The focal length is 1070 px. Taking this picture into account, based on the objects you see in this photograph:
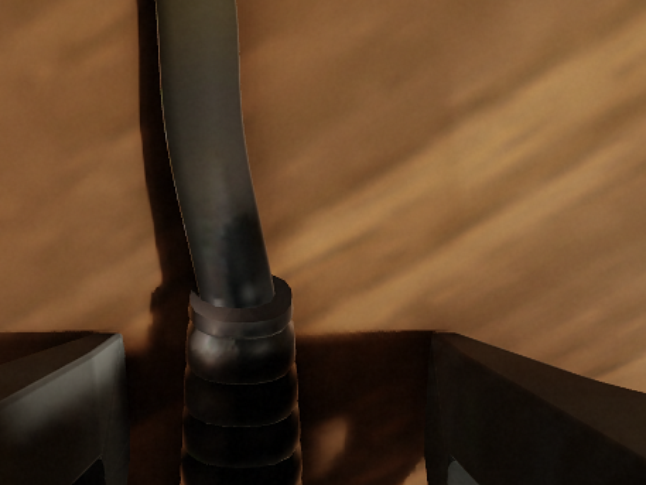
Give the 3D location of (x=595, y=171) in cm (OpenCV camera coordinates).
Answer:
(2.5, -0.6, 9.9)

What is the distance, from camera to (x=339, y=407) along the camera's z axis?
0.11m

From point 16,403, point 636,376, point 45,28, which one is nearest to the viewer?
point 16,403

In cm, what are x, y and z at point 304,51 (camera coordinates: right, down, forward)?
(-0.2, -1.6, 9.1)

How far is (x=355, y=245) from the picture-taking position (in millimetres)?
102

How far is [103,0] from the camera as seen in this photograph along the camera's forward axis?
0.287ft

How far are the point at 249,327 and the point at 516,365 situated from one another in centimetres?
2.3

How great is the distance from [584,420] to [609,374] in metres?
0.05

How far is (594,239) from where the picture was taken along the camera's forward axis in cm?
10.3

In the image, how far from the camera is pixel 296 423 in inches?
4.01

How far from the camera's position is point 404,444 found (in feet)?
0.38

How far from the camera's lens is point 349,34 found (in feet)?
0.29

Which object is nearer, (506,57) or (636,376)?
(506,57)

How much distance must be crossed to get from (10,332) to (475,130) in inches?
1.96

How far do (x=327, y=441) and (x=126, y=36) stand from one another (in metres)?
0.05

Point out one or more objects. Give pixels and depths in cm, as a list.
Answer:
- black power plug (231,465): 10.0 cm

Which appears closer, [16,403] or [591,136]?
[16,403]

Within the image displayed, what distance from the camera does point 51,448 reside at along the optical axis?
0.08m
